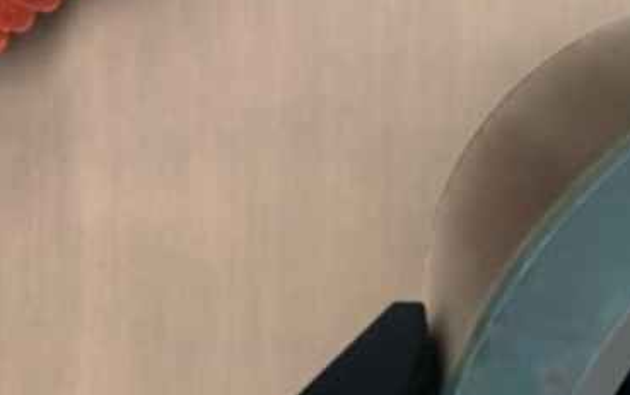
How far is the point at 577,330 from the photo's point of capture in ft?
0.24

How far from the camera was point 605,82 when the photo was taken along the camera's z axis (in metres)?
0.10

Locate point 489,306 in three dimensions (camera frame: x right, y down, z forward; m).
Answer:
(0.016, 0.010, 0.075)

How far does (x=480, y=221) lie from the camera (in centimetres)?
9.9

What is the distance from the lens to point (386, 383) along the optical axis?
0.08 meters

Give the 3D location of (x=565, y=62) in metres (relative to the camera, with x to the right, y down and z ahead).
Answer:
(0.038, -0.021, 0.127)

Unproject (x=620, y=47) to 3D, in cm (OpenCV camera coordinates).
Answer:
(4.1, -2.0, 11.1)

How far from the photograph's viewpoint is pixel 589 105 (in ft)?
0.31

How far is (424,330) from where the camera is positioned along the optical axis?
3.68 inches

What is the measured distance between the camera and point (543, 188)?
8.3 centimetres

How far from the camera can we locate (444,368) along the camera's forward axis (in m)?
0.08

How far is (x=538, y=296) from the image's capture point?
7.3 centimetres
